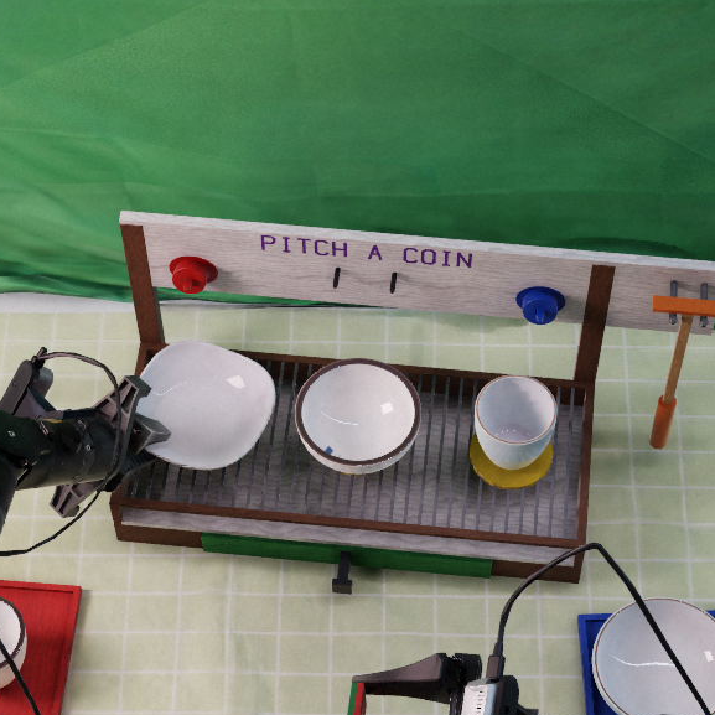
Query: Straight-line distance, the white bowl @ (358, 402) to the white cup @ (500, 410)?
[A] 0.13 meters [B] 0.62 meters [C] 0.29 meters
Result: [A] 0.13 meters
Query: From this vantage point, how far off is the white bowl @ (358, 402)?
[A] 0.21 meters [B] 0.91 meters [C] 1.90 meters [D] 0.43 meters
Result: [C] 1.90 meters
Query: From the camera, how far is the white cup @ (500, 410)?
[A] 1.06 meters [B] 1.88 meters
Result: [B] 1.88 meters
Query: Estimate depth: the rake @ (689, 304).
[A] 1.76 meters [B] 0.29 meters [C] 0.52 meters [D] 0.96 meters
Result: [A] 1.76 meters
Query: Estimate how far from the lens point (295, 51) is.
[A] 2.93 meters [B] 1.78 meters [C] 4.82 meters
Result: [B] 1.78 meters
